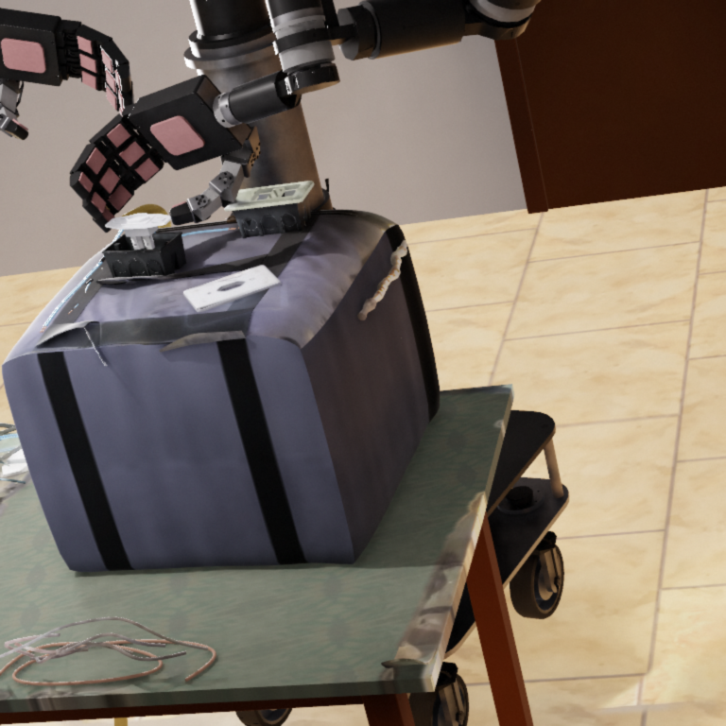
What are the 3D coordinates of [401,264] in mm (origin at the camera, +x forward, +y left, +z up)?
(2770, -56, 144)

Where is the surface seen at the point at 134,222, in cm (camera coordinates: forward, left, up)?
(258.1, 31.0, 19.1)

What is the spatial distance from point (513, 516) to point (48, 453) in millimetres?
1142

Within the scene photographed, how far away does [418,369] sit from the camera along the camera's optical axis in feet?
9.220

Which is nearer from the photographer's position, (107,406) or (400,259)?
(107,406)

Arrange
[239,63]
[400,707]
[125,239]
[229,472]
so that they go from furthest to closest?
[239,63] → [125,239] → [229,472] → [400,707]

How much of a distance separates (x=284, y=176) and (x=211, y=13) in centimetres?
28.2

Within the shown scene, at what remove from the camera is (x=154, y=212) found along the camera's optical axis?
2895mm

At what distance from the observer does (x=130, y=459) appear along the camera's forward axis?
2565 mm

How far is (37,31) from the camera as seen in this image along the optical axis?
2.816m

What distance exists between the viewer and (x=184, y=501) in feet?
8.446

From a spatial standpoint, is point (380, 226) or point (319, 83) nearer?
point (319, 83)

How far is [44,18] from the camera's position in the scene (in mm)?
2831

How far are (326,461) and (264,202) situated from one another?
1.378ft

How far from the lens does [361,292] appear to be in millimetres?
2607

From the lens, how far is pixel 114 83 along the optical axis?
281.0 cm

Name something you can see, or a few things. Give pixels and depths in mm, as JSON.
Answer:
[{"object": "cream switch plate", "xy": [262, 194], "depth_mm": 2731}, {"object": "black outlet box", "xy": [249, 221], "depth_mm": 2739}, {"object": "white outlet cover plate", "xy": [252, 281], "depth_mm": 2546}, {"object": "blue-purple bag", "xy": [298, 467], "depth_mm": 2493}, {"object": "white socket module", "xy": [141, 230], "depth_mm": 2581}]

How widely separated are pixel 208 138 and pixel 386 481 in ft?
1.745
